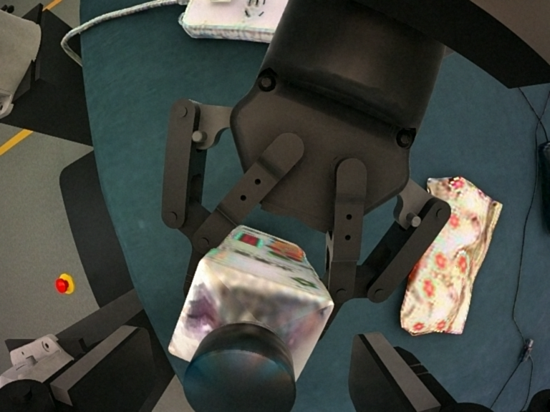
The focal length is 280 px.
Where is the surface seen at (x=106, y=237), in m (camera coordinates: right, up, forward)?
(-0.570, -0.105, 0.834)

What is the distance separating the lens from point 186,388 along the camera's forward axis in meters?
0.064

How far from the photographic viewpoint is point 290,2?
9.4 cm

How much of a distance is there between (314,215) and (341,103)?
0.158 feet

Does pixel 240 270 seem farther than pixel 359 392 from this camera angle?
Yes

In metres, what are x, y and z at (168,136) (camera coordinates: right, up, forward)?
(-0.047, 0.030, 0.116)

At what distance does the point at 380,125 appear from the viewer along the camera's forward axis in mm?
106

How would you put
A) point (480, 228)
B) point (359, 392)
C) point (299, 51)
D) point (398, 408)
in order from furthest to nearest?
1. point (480, 228)
2. point (299, 51)
3. point (359, 392)
4. point (398, 408)

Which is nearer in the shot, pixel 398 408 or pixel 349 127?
pixel 398 408

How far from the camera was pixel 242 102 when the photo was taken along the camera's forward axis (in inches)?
4.40

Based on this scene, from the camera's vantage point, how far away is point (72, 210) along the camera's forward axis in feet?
2.748

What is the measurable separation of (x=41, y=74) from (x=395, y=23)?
0.425 meters

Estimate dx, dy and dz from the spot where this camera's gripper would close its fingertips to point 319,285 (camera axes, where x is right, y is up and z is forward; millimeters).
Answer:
(28, 10, 53)

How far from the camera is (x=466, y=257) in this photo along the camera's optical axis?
0.710 feet

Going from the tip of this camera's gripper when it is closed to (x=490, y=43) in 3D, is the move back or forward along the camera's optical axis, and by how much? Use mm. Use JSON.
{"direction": "back", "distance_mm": 23}

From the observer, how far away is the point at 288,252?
0.625 ft

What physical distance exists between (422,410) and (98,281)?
3.478 ft

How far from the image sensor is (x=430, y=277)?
8.74 inches

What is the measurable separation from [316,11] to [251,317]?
0.107m

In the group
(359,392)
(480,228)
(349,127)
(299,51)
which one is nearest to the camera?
(359,392)

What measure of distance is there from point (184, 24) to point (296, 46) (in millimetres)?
205

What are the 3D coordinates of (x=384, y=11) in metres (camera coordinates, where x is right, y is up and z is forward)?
(0.030, 0.053, 0.060)

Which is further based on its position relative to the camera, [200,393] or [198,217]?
[198,217]

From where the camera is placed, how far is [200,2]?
0.728 ft

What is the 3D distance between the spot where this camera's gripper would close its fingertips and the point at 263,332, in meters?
0.012

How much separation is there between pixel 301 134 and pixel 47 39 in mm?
441

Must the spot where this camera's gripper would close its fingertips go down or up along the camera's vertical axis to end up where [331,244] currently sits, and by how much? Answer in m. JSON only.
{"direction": "up", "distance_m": 0.028}
